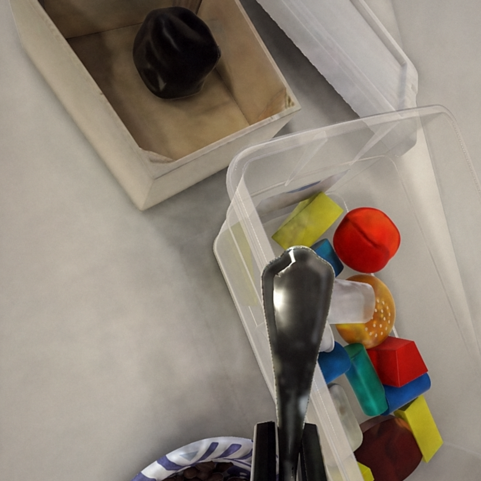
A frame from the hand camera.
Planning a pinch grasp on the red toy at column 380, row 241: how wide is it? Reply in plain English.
From the image, the width of the red toy at column 380, row 241 is estimated at 5.6 centimetres.
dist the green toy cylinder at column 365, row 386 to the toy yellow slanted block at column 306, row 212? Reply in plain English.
A straight line from the green toy cylinder at column 365, row 386 to the toy yellow slanted block at column 306, row 212 would be 16.2 centimetres long.
